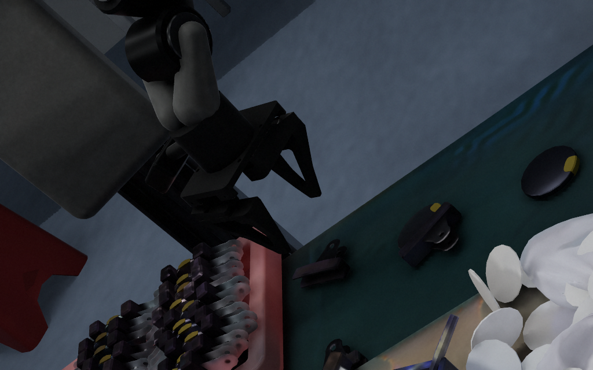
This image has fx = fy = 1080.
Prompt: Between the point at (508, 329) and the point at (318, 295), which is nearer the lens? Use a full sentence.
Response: Out of the point at (318, 295) and the point at (508, 329), closest to the camera is the point at (508, 329).

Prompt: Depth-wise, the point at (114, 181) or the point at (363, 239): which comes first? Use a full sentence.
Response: Of the two, the point at (114, 181) and the point at (363, 239), the one nearest the camera is the point at (363, 239).

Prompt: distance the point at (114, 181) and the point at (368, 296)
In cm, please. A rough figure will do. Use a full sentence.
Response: The 3D distance between the point at (114, 181) and the point at (368, 296) comes to 48 centimeters.

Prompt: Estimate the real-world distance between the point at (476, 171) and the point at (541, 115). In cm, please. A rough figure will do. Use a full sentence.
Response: The vector from the point at (476, 171) to the point at (541, 115) has a length of 7 centimeters.

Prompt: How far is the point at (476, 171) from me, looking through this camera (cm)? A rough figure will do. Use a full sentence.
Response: The point at (476, 171) has a depth from the camera of 94 centimeters.

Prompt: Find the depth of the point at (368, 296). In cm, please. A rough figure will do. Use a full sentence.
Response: Seen from the camera, the point at (368, 296) lies at a depth of 94 centimeters.

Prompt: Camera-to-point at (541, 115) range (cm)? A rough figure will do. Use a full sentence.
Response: The photo places the point at (541, 115) at a depth of 93 centimeters.

